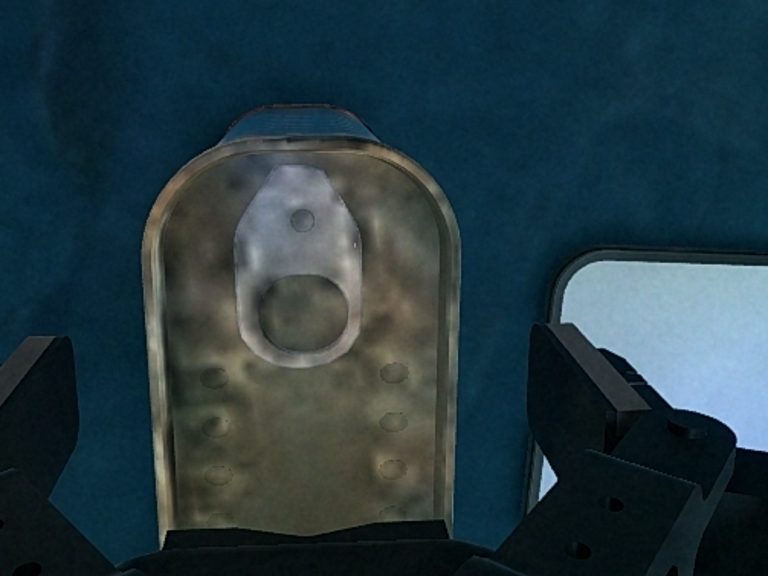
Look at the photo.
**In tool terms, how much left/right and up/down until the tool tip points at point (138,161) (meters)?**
left: 0.043m, then up: 0.030m

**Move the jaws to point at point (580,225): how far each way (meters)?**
right: 0.077m, then up: 0.011m

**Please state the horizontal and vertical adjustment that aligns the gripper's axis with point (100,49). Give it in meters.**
left: 0.051m, then up: 0.059m

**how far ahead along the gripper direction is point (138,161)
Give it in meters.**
0.063m

